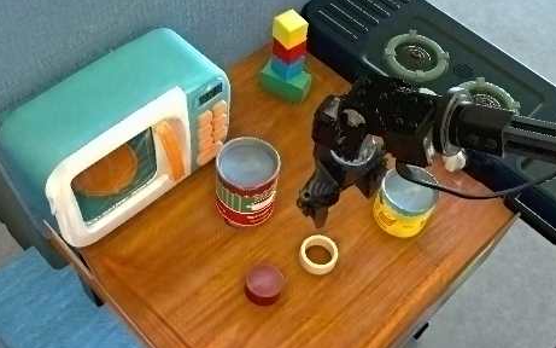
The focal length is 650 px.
Prompt: Please determine whether the teal toy microwave located at (117, 116) is closer to the camera than the green block located at (291, 88).
Response: yep

Prompt: is the ring located at (311, 267) further away than 1200 mm from cam
Response: nope

Prompt: Range to the yellow cube located at (293, 33)?
Response: approximately 765 mm

Prompt: Tell me how far into the scene the round block located at (264, 277) sits, measured from the camera.
Response: approximately 693 mm

Prompt: Compare the depth of the tomato sauce can located at (238, 170) and the surface at (319, 177). Which is farther?
Response: the tomato sauce can located at (238, 170)

Prompt: Could you tell me how far apart the green block located at (291, 88) and the teal toy microwave located at (117, 116) really are?
Response: approximately 278 mm

